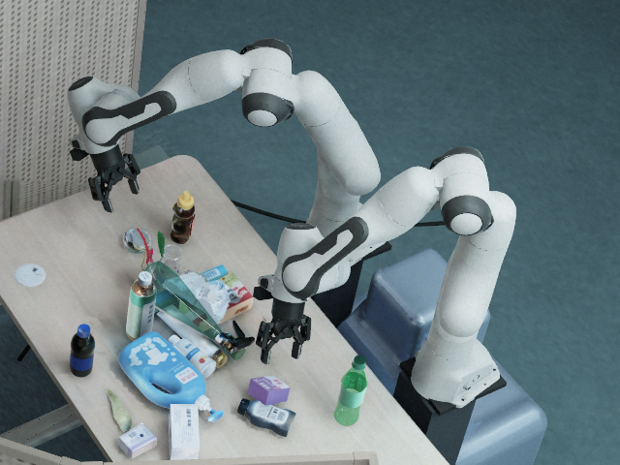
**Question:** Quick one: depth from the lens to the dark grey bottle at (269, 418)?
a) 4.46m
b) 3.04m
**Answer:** a) 4.46m

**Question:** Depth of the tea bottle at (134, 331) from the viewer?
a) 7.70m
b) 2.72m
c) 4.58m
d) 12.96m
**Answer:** c) 4.58m

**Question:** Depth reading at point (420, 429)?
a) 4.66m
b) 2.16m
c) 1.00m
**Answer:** a) 4.66m

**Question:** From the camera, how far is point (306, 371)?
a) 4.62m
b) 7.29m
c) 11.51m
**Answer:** a) 4.62m

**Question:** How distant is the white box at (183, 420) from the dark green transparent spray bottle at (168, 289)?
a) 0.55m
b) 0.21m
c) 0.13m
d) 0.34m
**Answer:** d) 0.34m

